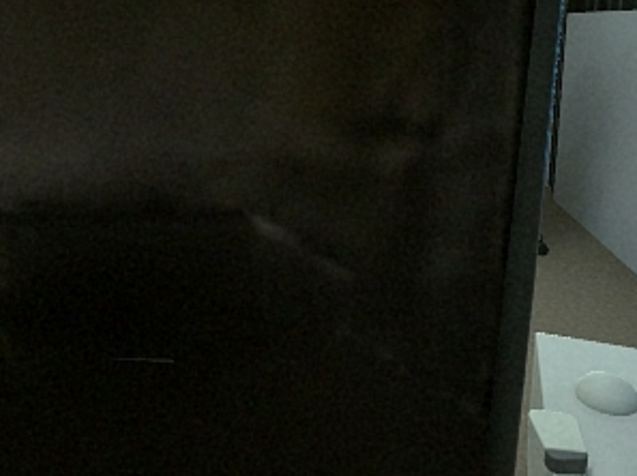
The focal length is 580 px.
The camera is separated from the small rectangular block at [556, 442] by 100 cm.
The distance between the lens and the spot at [550, 20] is 29 cm.
In camera coordinates, the white dome at [614, 391] has a depth of 112 cm.
Along the camera's viewing axis, the spot at [275, 402] is 34 cm out.
The Euclidean distance from the white dome at [614, 391] to the small rectangular block at [556, 442] measures 19 cm.
